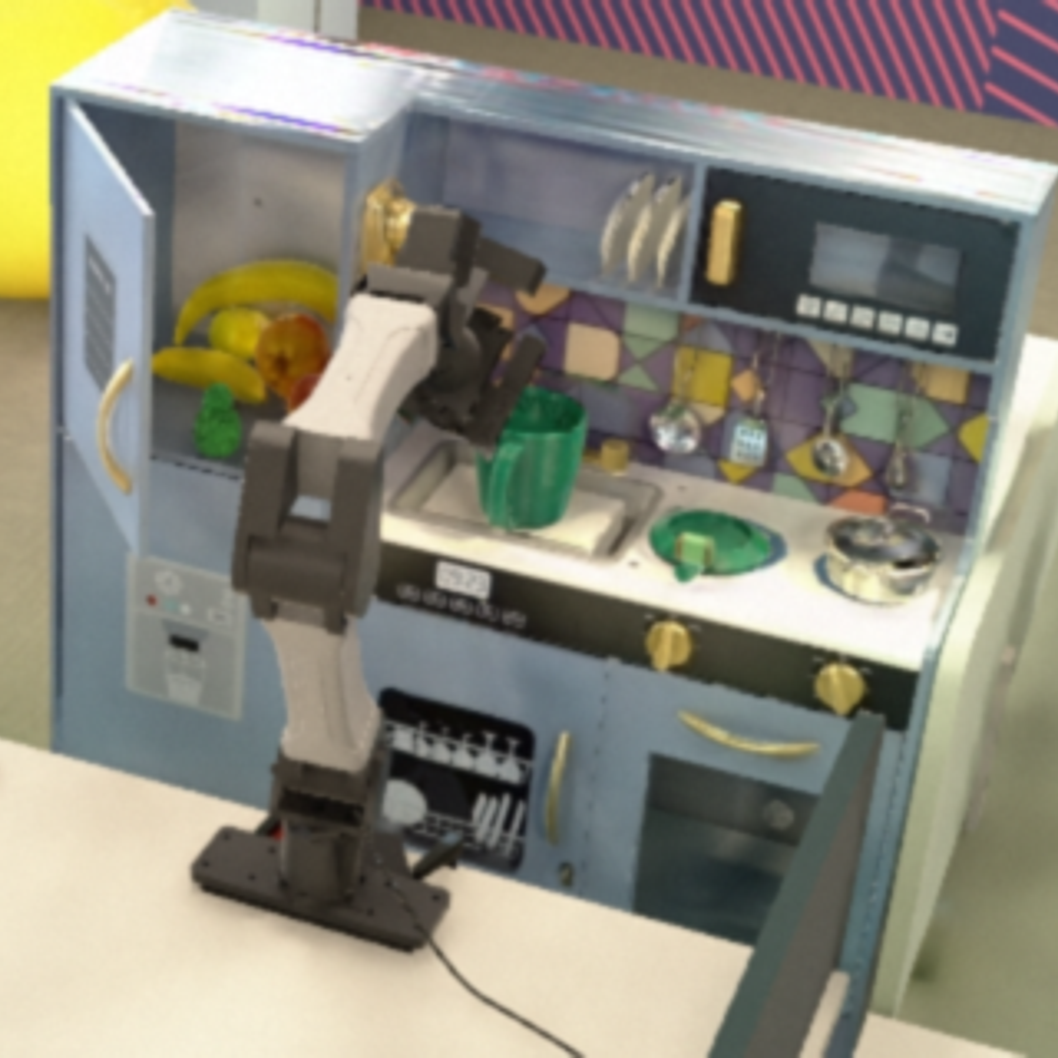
I'm about to grab the microwave door at pixel [854, 236]. How wide is it?
Answer: 0.4 ft.
What's the distance to the yellow fruit at pixel [223, 365] from the camera position?
Answer: 7.8 ft.
Measure the microwave door at pixel [854, 236] to the yellow fruit at pixel [223, 365], straight line.
Answer: 2.0 ft.
